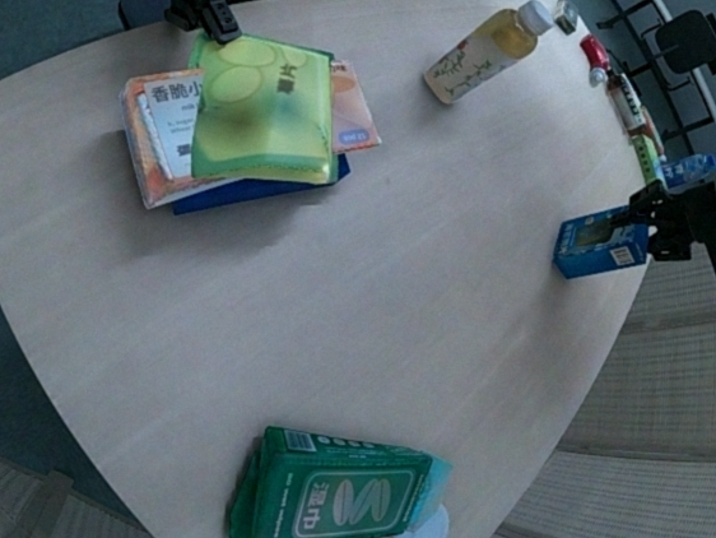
camera to the tea bottle near (493, 37) longer than camera to the orange biscuit package near (162, 110)?
Answer: yes
Could you estimate how far the blue drink bottle near (698, 162) is from the camera?
Answer: 825 millimeters
Camera distance of the dark green package near (371, 481)?
Answer: 320 millimeters
